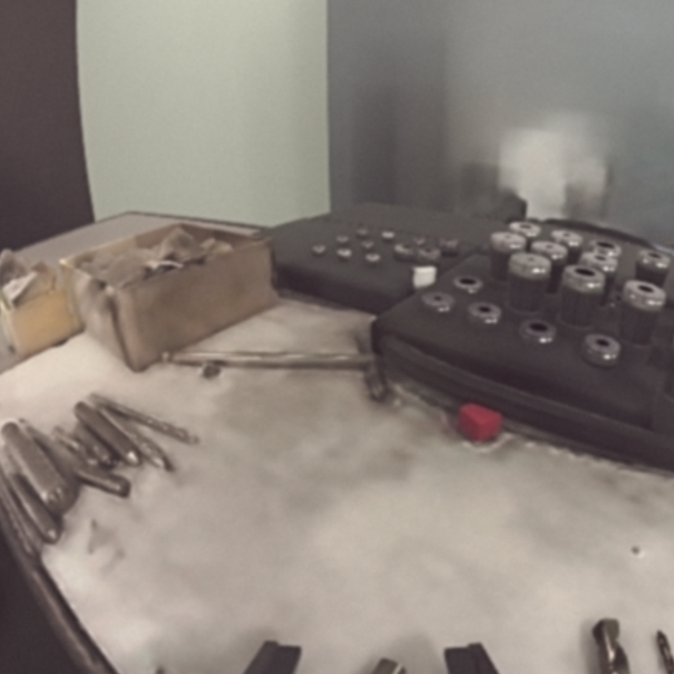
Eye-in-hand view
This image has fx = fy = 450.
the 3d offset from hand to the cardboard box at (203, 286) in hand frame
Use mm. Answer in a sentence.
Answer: I'd say 142 millimeters left, 182 millimeters up and 200 millimeters forward.
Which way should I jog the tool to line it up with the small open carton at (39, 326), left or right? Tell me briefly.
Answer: Confirmed: left.
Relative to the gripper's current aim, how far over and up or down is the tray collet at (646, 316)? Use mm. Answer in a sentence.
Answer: Move the gripper 167 millimeters right and 140 millimeters up.
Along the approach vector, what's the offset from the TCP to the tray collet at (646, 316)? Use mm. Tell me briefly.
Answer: Approx. 110 millimeters.
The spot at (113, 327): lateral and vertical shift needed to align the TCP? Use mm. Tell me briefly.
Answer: Approximately 207 millimeters left and 144 millimeters up.
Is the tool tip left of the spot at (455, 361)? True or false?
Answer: True.
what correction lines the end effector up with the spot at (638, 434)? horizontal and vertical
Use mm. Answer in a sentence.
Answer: Move 141 millimeters right and 70 millimeters up.
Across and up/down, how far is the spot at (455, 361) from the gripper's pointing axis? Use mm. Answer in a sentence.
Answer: The in-plane displacement from the gripper axis to the spot at (455, 361) amounts to 48 millimeters right and 116 millimeters up.
